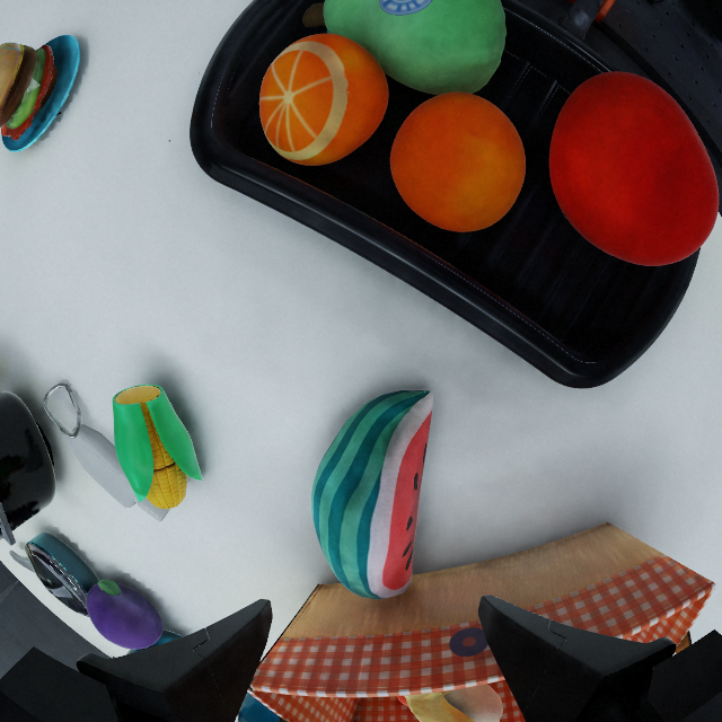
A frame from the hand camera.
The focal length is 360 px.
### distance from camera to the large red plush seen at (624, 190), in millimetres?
about 82 mm

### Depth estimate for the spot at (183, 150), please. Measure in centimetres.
about 15.3 cm

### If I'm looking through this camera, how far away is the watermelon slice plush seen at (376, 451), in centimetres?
about 14.6 cm

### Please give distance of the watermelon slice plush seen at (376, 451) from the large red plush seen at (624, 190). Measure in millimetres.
about 136 mm

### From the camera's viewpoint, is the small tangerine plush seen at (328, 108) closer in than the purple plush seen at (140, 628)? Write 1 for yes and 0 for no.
1

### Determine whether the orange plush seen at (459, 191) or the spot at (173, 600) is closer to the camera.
the orange plush seen at (459, 191)

